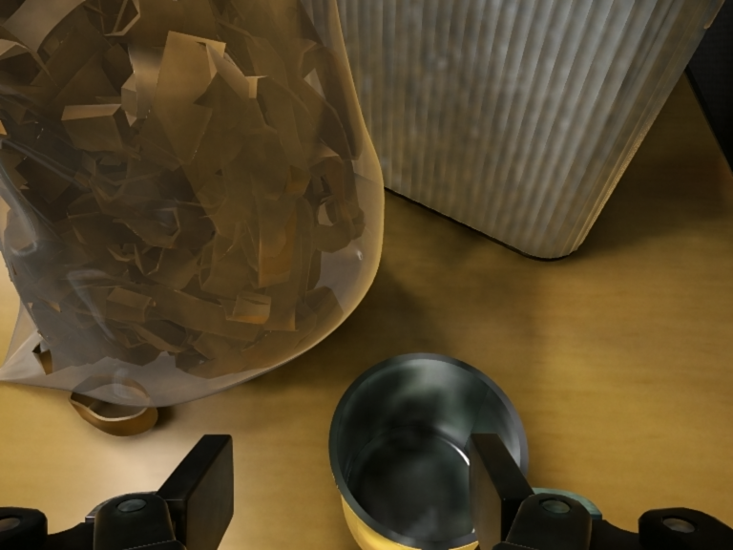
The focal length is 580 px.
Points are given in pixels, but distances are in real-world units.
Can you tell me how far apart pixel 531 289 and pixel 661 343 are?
0.211ft

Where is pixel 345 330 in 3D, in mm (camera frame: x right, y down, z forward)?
(-10, 27, 278)

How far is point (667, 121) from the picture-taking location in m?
0.374

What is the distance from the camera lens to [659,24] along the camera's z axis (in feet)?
0.624

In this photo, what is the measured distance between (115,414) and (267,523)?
0.083 m

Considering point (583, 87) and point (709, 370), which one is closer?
point (583, 87)

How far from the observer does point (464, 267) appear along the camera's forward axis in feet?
0.988

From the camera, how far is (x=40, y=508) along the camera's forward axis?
22.8 cm

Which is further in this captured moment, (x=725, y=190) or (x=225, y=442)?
(x=725, y=190)

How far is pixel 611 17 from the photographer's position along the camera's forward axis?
194 millimetres

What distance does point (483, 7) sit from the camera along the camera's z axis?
217mm

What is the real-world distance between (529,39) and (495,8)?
0.056ft

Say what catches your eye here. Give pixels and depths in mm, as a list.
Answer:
- rubber band [146, 420]: 241 mm

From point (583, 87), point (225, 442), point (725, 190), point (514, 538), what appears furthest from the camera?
point (725, 190)

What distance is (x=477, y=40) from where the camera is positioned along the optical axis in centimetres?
22.8

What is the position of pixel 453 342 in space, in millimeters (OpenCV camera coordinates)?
(41, 32, 274)

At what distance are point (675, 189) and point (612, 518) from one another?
0.199 metres

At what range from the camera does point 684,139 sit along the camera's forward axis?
1.193 ft
